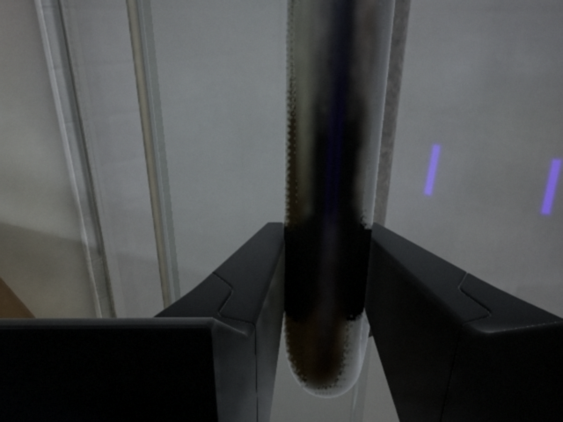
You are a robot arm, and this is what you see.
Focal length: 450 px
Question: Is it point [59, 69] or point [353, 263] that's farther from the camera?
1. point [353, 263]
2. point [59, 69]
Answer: 2

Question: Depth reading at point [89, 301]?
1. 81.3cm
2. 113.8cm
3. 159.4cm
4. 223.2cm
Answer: 2

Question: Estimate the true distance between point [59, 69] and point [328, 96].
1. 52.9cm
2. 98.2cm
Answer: 2

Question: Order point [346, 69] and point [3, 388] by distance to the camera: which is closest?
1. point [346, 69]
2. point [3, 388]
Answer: 2

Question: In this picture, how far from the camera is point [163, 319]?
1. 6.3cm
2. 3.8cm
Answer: 2

